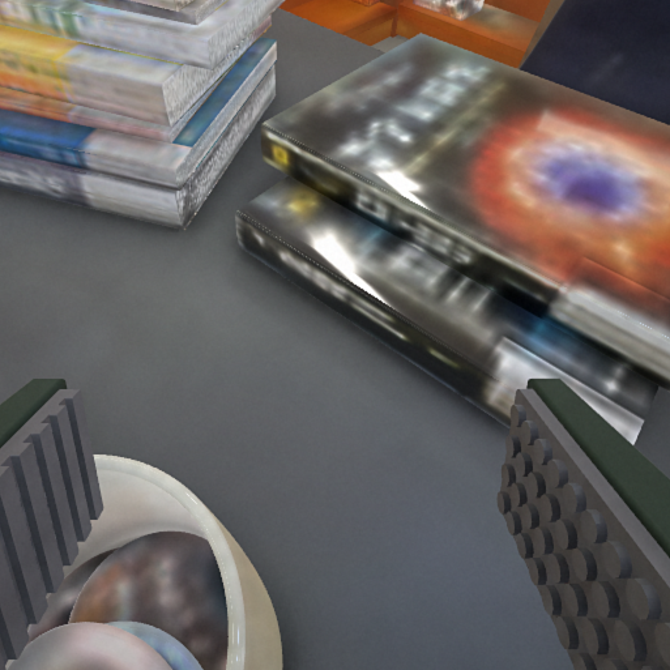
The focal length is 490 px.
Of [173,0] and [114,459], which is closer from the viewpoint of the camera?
[114,459]

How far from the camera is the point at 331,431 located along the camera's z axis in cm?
21.9

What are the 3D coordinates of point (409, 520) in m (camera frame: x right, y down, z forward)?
(0.029, 0.073, 0.200)

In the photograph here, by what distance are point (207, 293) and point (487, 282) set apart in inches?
5.67

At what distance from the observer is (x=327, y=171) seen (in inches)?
9.94

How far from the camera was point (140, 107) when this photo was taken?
9.96 inches

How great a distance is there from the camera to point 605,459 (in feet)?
0.18

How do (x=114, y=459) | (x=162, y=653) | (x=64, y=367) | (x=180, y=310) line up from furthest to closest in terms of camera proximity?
(x=180, y=310) > (x=64, y=367) > (x=162, y=653) > (x=114, y=459)

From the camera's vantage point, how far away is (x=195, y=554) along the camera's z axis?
0.534 feet

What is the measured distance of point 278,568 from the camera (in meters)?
0.19

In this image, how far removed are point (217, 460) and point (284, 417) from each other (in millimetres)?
34

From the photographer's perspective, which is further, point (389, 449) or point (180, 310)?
point (180, 310)

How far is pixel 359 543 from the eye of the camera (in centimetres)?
19.3

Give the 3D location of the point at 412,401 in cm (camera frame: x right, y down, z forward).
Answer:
(3.6, 3.1, 23.0)

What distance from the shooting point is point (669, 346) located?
19.4 centimetres

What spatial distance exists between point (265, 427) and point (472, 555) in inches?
3.82

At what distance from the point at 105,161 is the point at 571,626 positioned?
279 mm
